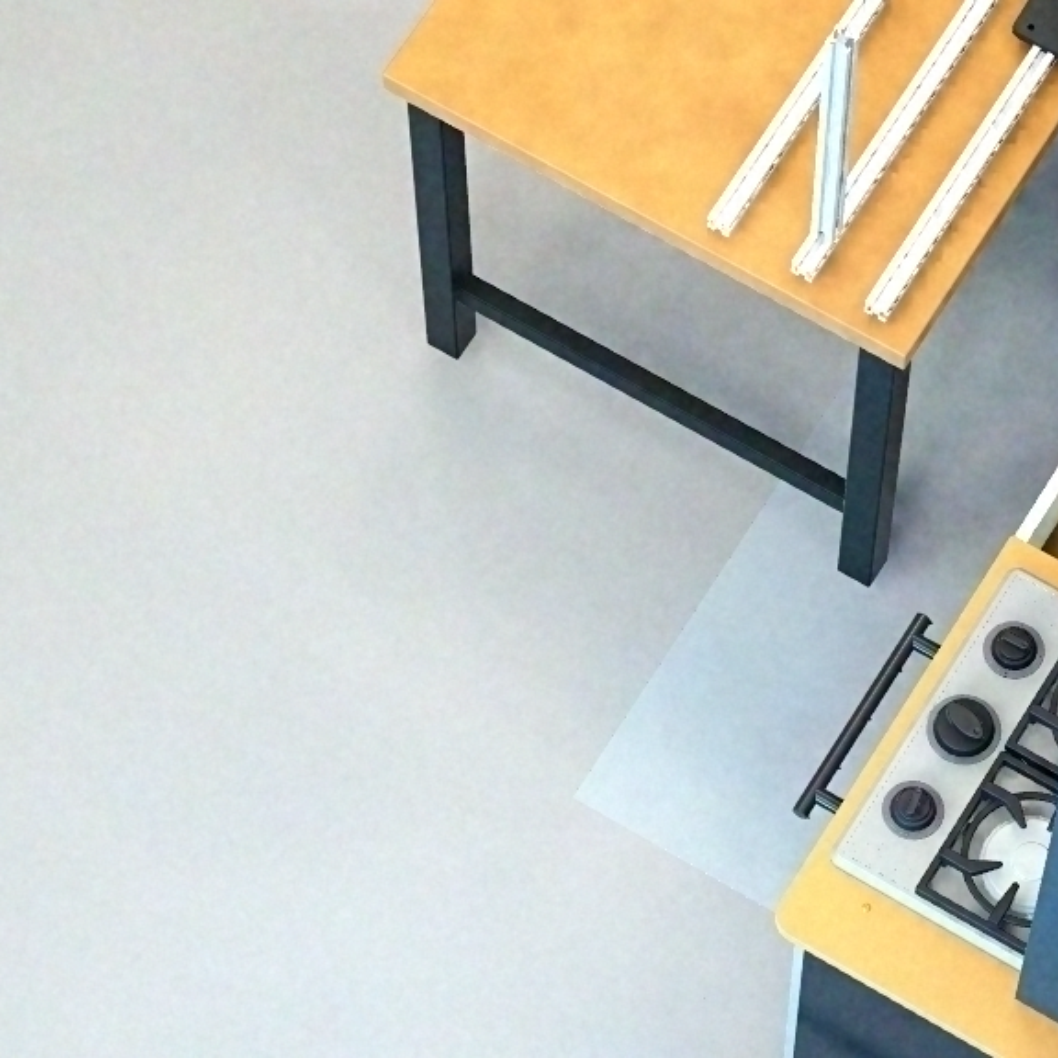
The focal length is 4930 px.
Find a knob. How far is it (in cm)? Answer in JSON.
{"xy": [963, 717], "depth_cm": 386.6}
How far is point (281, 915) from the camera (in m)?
4.39
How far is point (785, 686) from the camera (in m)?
4.48
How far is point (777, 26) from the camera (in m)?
4.16
